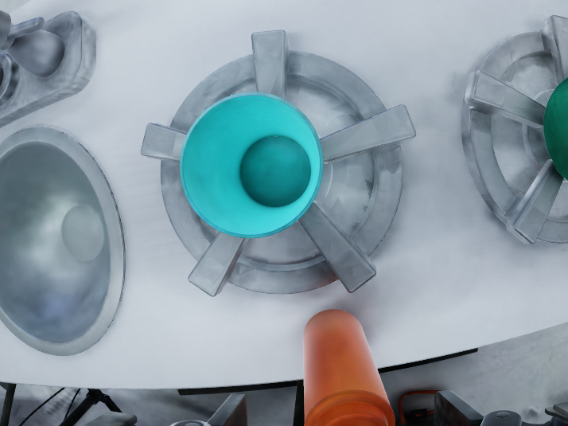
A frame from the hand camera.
### Estimate depth: the grey sink bowl near (40, 220). (in centimetres) Return JSON.
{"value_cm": 27.7}

### When you look at this photo, can you tell me which of the two, the faucet handle near (28, 52) or the orange bottle near (328, 364), is positioned farther away from the camera that took it? Return JSON.
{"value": "faucet handle"}

### So how far away from us is the teal cup near (238, 144) in this picture (centimetres)? Return JSON.
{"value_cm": 16.9}

### depth of point (153, 264)
(in centimetres) Return JSON.
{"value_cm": 21.2}

